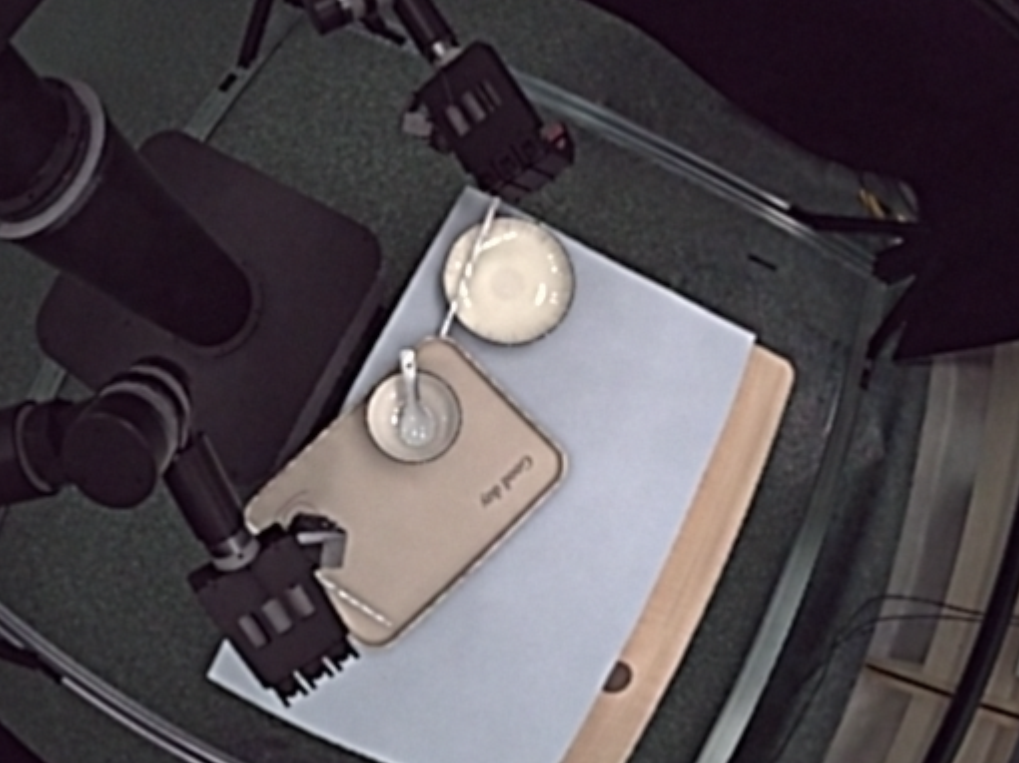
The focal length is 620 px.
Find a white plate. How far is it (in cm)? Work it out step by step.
Location: (506, 312)
Edges: (497, 343), (545, 227)
Apparent size = √((545 − 497)² + (343 − 227)²) = 126 px
True size ≈ 17.7 cm
Distance from the camera = focal length × true size ÷ apparent size = 620 × 17.7 ÷ 126 = 87.1 cm
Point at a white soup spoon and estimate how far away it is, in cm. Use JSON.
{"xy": [414, 426], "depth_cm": 77.3}
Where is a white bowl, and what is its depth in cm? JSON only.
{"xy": [394, 396], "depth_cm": 78.0}
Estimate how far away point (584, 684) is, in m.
0.727
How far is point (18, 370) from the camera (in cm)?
129.2
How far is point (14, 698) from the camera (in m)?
1.042
